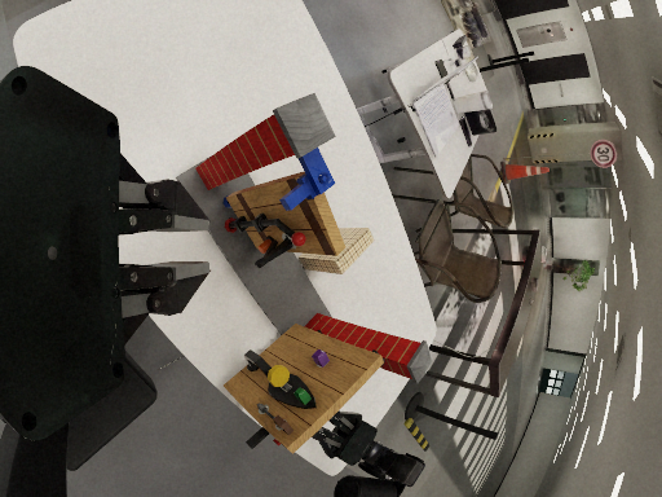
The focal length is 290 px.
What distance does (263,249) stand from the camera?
0.383 meters

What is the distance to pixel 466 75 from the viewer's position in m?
1.397

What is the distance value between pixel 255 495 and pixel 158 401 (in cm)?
96.2

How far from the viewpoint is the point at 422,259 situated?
5.089 feet

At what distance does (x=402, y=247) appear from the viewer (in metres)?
0.773

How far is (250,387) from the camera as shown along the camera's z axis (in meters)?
0.390

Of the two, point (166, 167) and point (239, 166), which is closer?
point (239, 166)

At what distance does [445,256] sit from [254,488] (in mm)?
1923

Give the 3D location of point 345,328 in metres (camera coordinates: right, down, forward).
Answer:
(0.026, 0.137, 0.492)

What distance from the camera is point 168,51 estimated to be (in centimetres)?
34.5

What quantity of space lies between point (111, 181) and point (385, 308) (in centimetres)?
72.1

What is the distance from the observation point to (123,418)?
727 mm

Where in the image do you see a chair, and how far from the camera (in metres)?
[446,265], 1.802 metres

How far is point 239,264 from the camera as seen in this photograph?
453 millimetres

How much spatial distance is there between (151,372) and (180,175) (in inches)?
41.40

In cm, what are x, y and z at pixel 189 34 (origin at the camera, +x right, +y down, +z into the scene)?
(-24.1, -36.4, 36.2)

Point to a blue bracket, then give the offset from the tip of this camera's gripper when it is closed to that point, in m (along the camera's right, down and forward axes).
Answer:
(288,201), offset (0.046, -0.040, 0.096)

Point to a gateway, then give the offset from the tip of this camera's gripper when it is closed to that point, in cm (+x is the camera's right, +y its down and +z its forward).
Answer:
(230, 163), offset (-3.4, -9.8, 16.2)

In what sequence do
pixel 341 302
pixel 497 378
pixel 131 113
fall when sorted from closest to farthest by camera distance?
pixel 131 113, pixel 341 302, pixel 497 378

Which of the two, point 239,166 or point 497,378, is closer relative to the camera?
point 239,166
